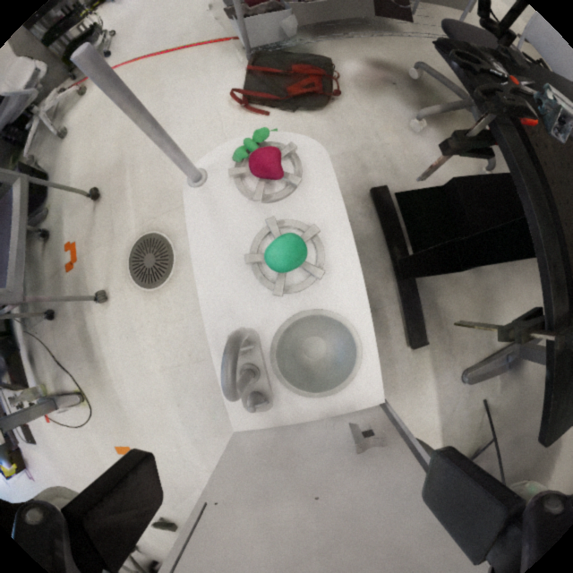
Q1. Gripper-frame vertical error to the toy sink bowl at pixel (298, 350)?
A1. The up/down offset of the toy sink bowl at pixel (298, 350) from the tool axis, in the gripper frame, is 3.2 centimetres down.

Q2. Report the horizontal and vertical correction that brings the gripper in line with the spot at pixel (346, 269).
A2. That's 10.5 centimetres to the right and 12.1 centimetres up.

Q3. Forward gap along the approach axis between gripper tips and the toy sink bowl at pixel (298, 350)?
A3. 43.2 centimetres or so.

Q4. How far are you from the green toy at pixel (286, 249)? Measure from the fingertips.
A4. approx 32.2 centimetres

